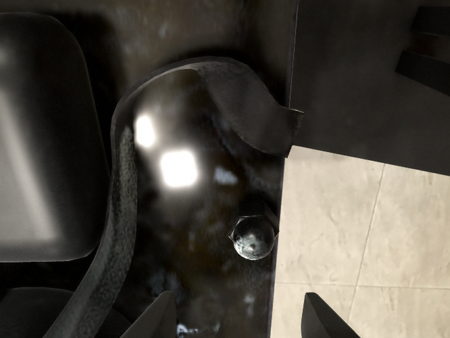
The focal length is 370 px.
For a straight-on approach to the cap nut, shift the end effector 8 mm right and 3 mm up.
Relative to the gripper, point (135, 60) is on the left.
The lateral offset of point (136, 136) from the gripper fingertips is 39 mm left.
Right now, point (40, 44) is 90 mm from the gripper tips.
